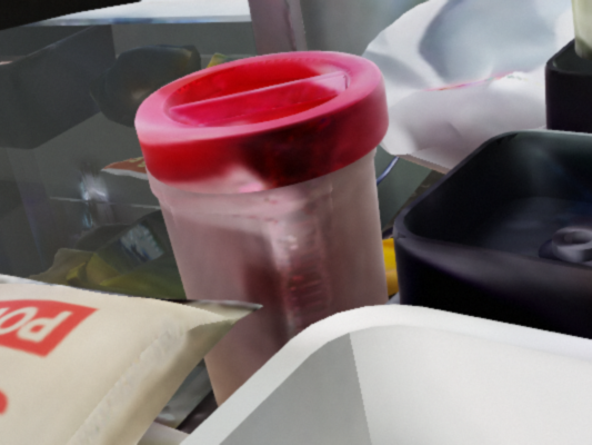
> whats closer to the camera the point at <578, 359> or the point at <525, 275>
the point at <578, 359>
> Please determine how far apart the point at <448, 381> and the point at <525, 275> are. Round it.
0.14 meters
> As seen in the photo, which lies farther from the camera: the point at <497, 312> or the point at <299, 169>?
the point at <299, 169>
> How far off is the point at <359, 315> from whoever took this picture? Round it.
0.26 meters
> depth check: the point at <113, 305> vs the point at <448, 381>, which is farther
the point at <113, 305>
